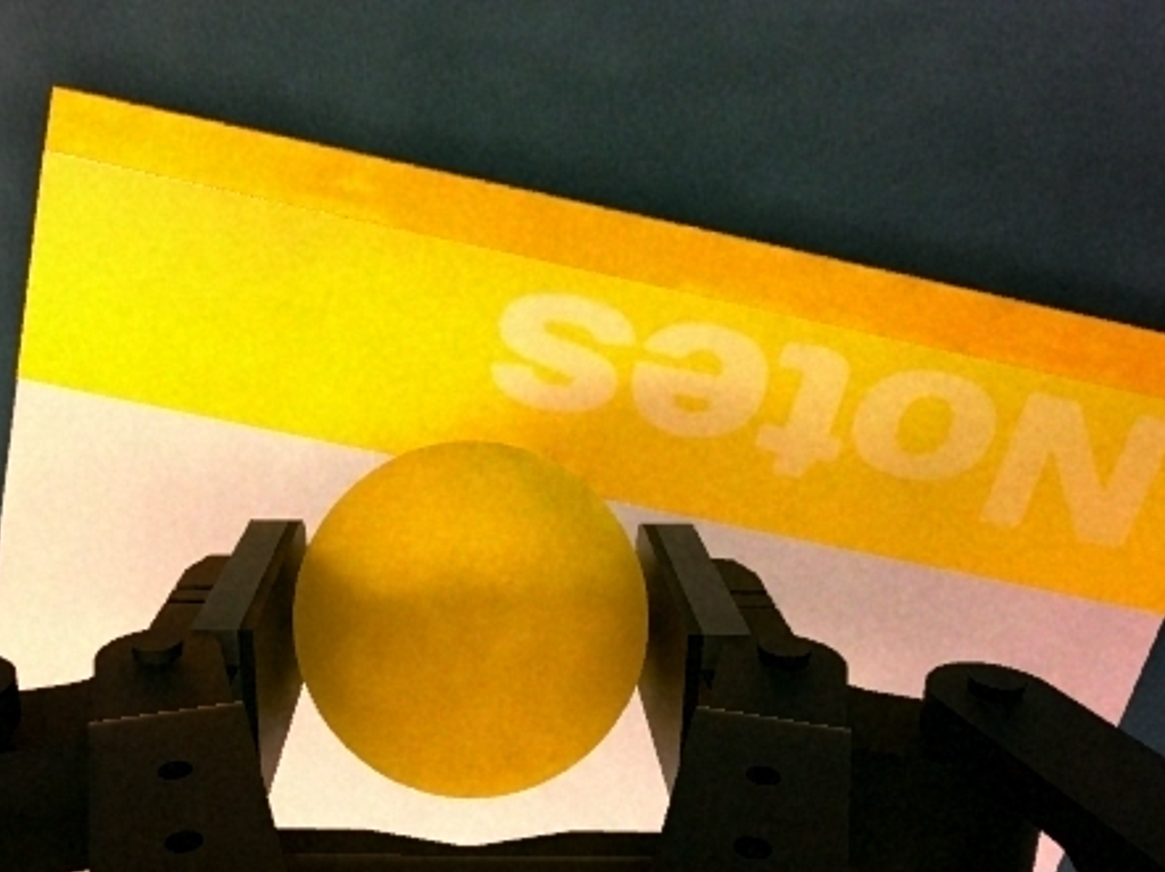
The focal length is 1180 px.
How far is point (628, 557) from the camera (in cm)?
14.4
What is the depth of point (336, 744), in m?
0.221
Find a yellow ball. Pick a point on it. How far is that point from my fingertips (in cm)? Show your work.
Where the fingertips would meet: pixel (470, 602), depth: about 15.5 cm
Yellow ball: pixel (512, 599), depth: about 13.1 cm
Ahead = object depth - fingertip depth = 13.1 - 15.5 = -2.4 cm
Right of the fingertips: about 0.5 cm
Down from the fingertips: about -0.3 cm
Total distance = sqrt(ahead^2 + right^2 + down^2) = sqrt((-2.4)^2 + 0.5^2 + (-0.3)^2) = 2.5 cm
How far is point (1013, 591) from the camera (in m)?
0.212
